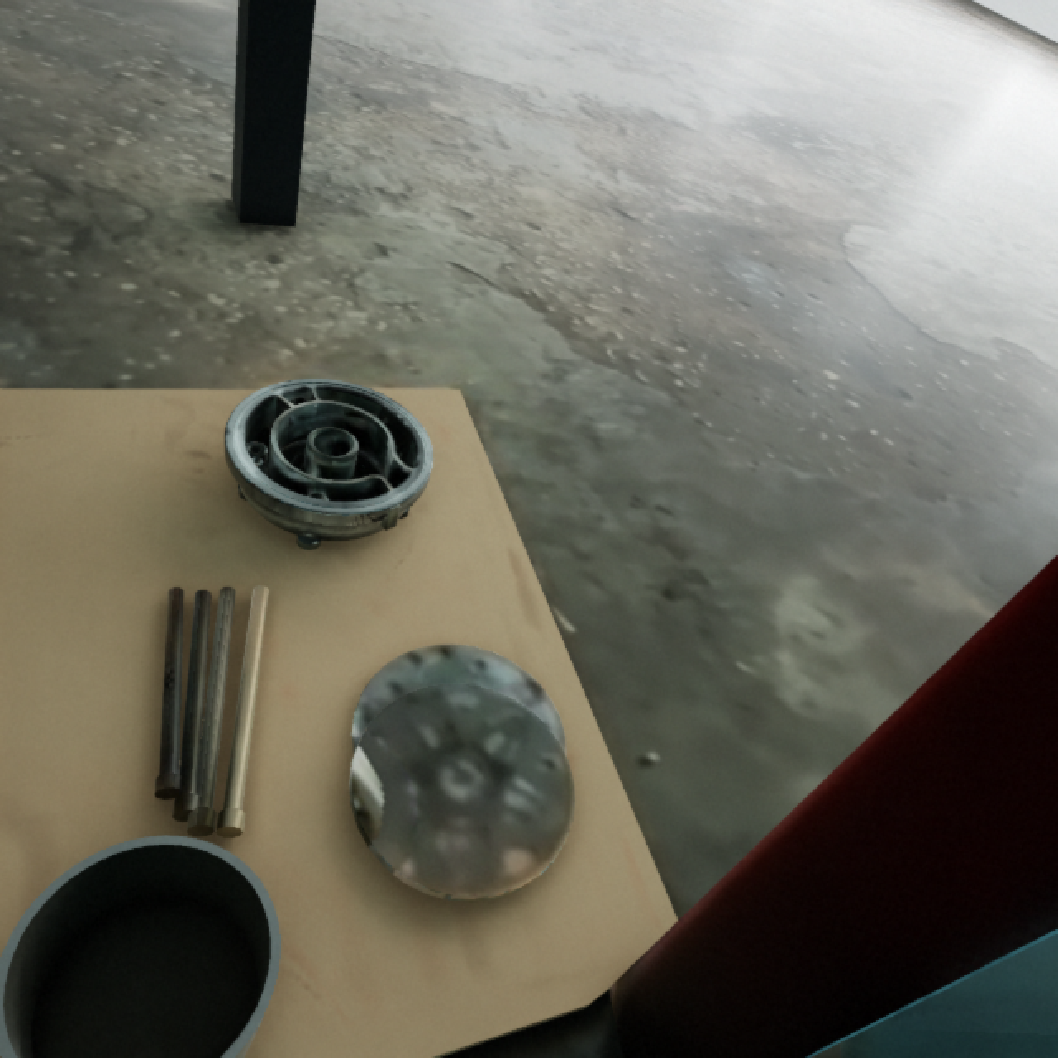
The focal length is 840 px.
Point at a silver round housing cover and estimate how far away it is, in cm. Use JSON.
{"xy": [290, 450], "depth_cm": 46.4}
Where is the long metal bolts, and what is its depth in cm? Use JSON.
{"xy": [197, 797], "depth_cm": 32.1}
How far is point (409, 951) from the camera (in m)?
0.311
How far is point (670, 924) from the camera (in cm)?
34.5
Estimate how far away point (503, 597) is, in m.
0.445
